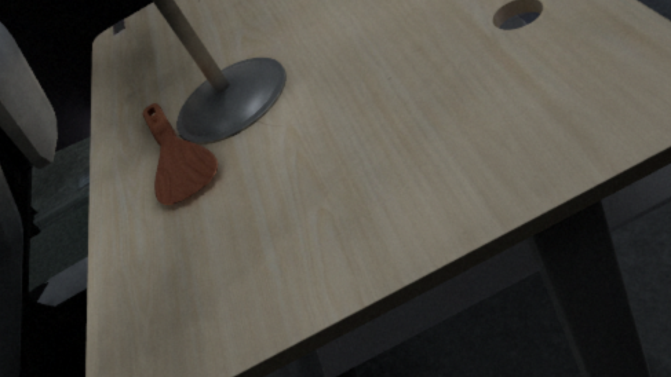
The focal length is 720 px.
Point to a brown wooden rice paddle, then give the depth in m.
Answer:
(177, 156), 0.813 m

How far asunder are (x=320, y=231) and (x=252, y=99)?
0.793 ft

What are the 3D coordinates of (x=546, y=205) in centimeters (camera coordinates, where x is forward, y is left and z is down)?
(55.7, -16.2, 1.3)

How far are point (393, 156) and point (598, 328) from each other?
0.253 metres

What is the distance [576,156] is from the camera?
578mm

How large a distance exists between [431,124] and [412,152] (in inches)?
1.43

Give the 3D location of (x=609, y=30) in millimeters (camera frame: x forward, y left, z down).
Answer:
(661, -251, -145)

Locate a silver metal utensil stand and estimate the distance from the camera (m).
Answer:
(243, 81), 0.843 m

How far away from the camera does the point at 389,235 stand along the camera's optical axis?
604 mm

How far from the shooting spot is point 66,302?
127.2cm

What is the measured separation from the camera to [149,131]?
2.937 ft

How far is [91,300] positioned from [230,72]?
32.3cm

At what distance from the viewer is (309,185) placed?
0.693 m

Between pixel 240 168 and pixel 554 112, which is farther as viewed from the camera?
pixel 240 168

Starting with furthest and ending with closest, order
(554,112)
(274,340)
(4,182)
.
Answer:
(4,182) > (554,112) > (274,340)

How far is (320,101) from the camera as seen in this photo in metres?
0.781

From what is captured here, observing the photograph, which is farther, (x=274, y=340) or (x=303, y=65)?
(x=303, y=65)

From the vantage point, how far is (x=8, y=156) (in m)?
0.858

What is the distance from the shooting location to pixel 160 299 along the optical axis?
26.46 inches
